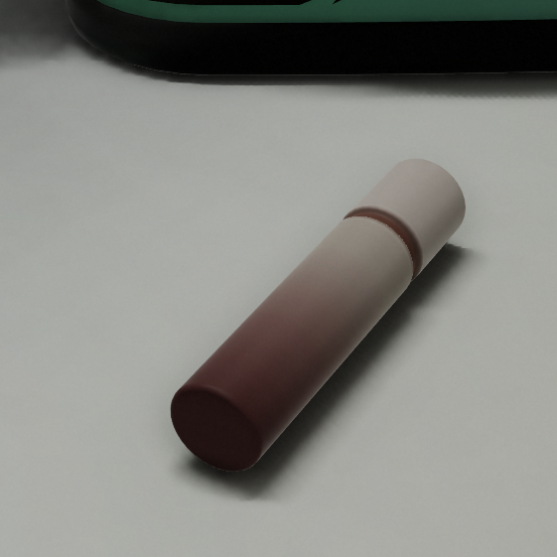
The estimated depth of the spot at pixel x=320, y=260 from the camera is 343 mm.
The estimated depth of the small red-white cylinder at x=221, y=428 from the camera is 315 mm.
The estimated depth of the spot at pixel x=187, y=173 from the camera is 411 mm.
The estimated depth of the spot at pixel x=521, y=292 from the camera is 364 mm.
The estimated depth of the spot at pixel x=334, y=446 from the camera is 327 mm.
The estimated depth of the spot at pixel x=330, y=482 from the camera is 319 mm.
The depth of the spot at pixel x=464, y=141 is 416 mm.
